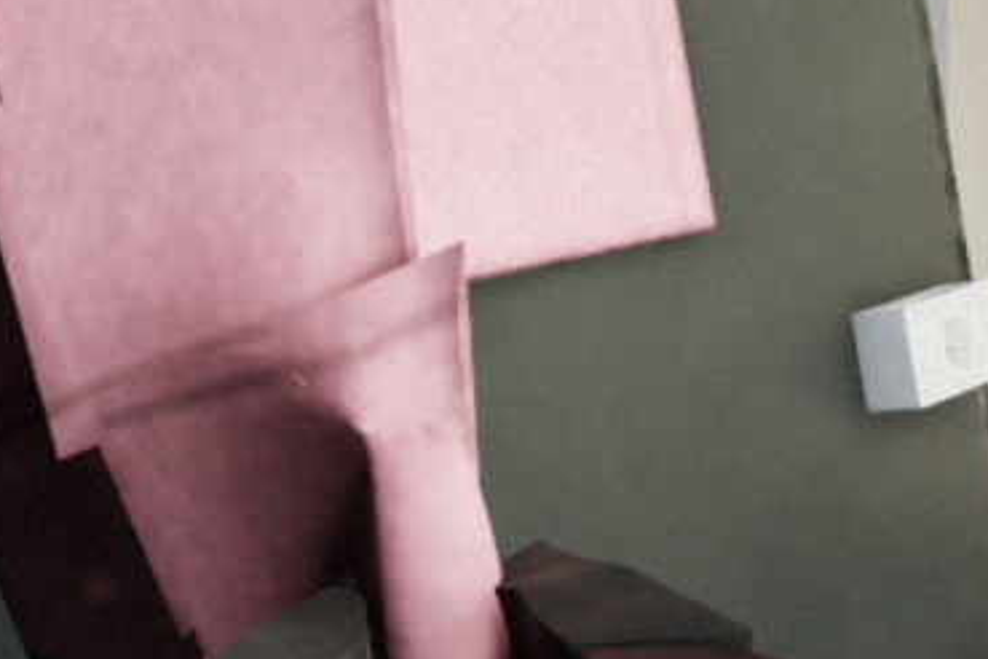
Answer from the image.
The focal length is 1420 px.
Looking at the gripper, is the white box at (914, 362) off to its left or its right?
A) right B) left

A

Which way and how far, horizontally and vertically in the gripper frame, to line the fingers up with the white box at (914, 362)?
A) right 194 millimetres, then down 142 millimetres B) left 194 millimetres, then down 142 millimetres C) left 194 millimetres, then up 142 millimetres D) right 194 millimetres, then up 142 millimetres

A

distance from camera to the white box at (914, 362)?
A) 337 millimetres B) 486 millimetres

B

